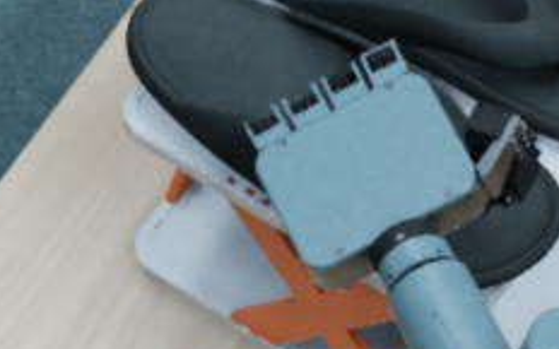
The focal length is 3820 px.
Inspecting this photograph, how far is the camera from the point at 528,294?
2413 millimetres

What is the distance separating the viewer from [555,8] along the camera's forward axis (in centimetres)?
226.5

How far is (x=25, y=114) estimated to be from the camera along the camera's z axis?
3209mm

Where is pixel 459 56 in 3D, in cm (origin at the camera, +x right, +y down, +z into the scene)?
(10.8, -7.1, 229.2)

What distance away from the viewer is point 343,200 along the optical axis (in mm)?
2094

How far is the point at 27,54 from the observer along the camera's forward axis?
3240 mm

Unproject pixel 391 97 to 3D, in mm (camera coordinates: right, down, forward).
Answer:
(62, -43, 2118)

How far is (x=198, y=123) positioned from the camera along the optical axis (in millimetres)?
2239

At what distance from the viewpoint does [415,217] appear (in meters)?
2.073

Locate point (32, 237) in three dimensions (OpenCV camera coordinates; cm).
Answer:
(-15.9, 4.0, 245.3)

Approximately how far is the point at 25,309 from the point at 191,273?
10.8 centimetres

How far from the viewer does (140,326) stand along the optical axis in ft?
7.933

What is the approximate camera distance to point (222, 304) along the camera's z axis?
7.905 ft
